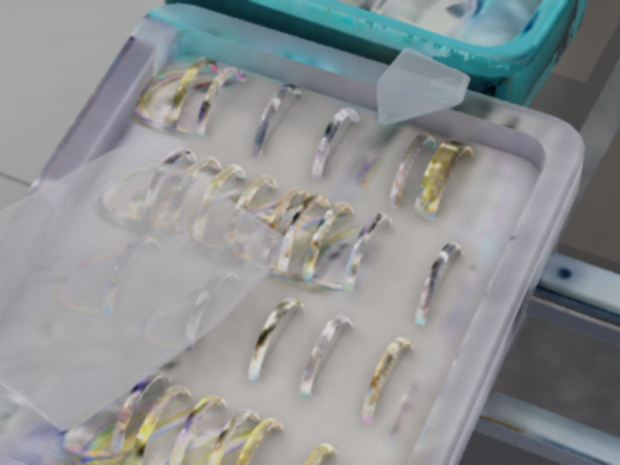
### What distance is there between the wide gold bangle at <433, 184> and the silver bangle at <426, 297>? A rough figure will do.
9 centimeters

### The silver bangle at <426, 297>: more than 160 centimeters from the lens or not? True or false?
false

### I'm trying to figure out how much farther back the surface at <376, 4> is than the surface at <133, 457>. Any idea? A rough figure will do.
25 centimeters

### whats closer to the camera the surface at <366, 430> or the surface at <566, 1>
the surface at <366, 430>

### Depth reading at the wide gold bangle at <433, 184>? A rough figure will do.
116 centimeters

### Camera-to-surface at <357, 202> range? A rough figure will do.
118 centimeters

### Say the depth of the surface at <240, 182>. A rough figure will do.
119 centimeters

